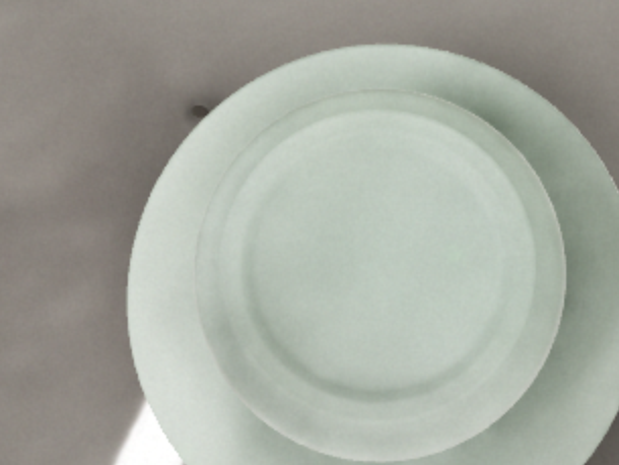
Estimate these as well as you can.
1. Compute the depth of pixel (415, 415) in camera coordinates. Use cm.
11.0 cm
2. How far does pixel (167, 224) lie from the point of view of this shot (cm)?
13.9 cm
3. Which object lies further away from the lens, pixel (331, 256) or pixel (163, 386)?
pixel (163, 386)
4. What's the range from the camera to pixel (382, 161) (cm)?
11.3 cm
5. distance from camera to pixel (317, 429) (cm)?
11.1 cm
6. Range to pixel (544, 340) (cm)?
11.2 cm
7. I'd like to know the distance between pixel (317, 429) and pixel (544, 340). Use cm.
1.9 cm
